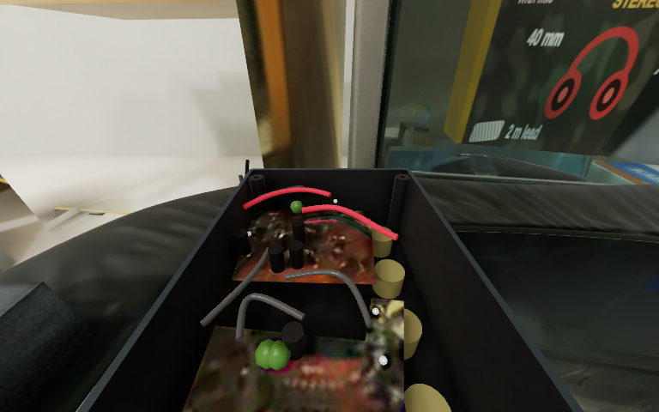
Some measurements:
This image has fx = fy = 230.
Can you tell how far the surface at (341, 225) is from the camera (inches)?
5 inches, roughly.
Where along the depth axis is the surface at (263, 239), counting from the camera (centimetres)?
The depth is 11 centimetres.
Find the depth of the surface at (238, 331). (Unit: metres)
Its depth is about 0.06 metres.
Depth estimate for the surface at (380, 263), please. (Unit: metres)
Somewhere near 0.11 metres.
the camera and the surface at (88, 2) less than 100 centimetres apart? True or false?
true
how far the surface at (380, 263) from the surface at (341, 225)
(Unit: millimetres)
27 millimetres
